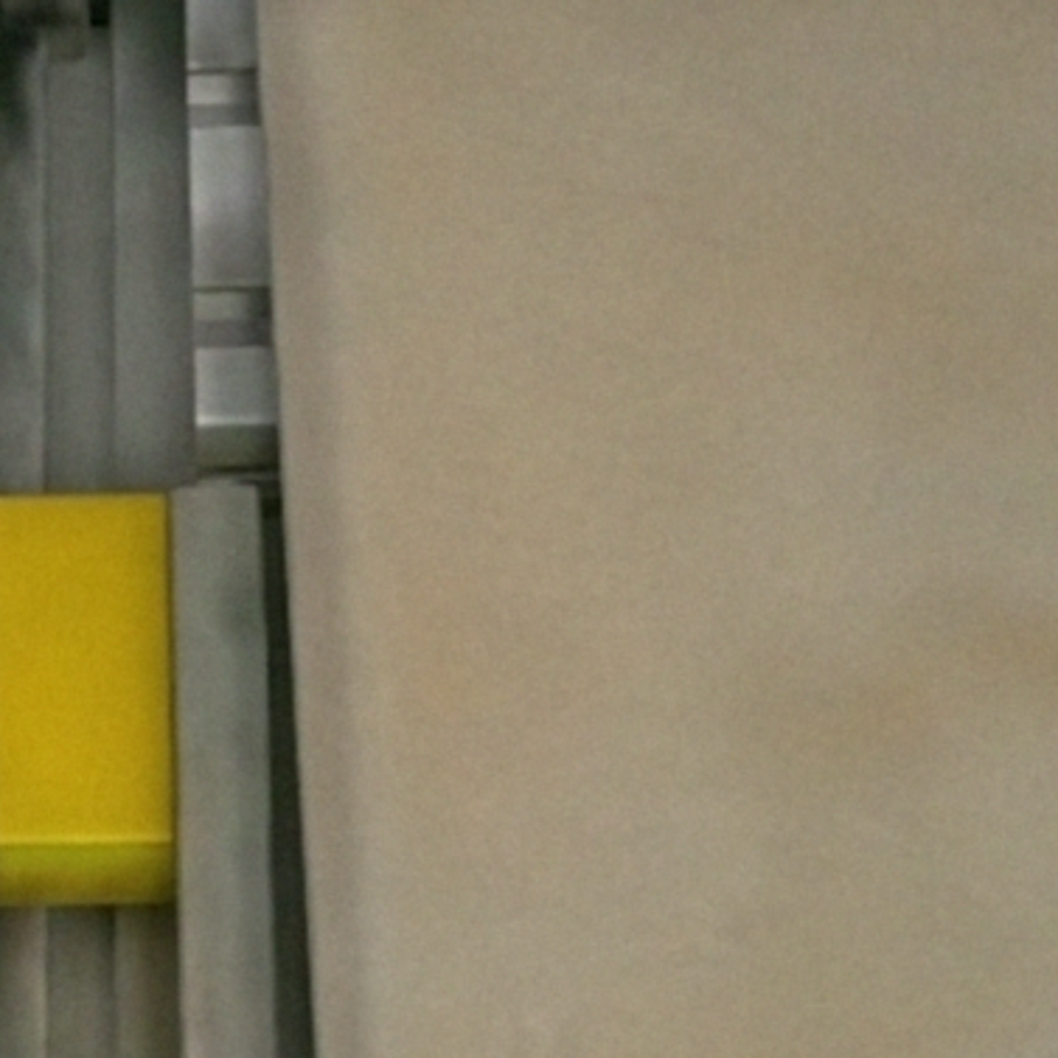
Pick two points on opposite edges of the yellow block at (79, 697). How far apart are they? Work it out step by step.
Real span ≈ 4.9 cm
Edge pixels: (77, 494), (82, 903)
Span in the image = √((82 − 77)² + (903 − 494)²) = 409 px
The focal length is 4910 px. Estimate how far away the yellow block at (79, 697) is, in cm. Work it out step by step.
Depth = focal length × real span ÷ span in the image = 4910 × 4.9 ÷ 409 = 58.8 cm
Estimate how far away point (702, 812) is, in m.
0.556
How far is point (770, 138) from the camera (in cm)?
58.4
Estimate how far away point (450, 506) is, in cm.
56.9
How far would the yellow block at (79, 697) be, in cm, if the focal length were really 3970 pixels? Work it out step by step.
Depth = focal length × real span ÷ span in the image = 3970 × 4.9 ÷ 409 = 47.6 cm
